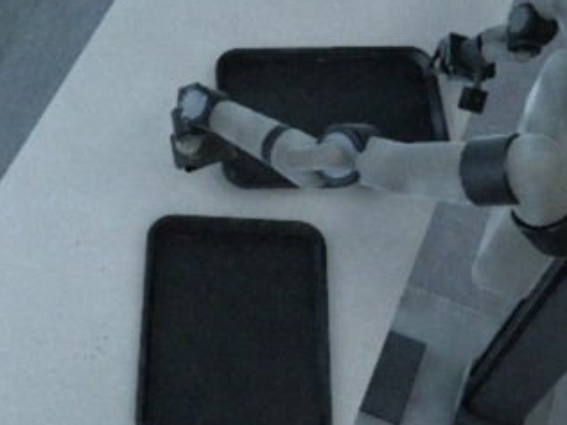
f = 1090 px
The camera sees the black tray seen at (x=259, y=355) at a depth of 1.78 m.
Taking depth into account, the black tray seen at (x=259, y=355) and pixel (x=300, y=198) are 0.31 m apart.
The camera is separated from pixel (x=300, y=198) by 1.95 m.
From the viewpoint of this photo, pixel (x=76, y=330) is 1.77 m away.
The camera sees pixel (x=241, y=164) at a depth of 1.96 m.
Comparing pixel (x=523, y=74) and pixel (x=158, y=268), the more distant object is pixel (x=523, y=74).
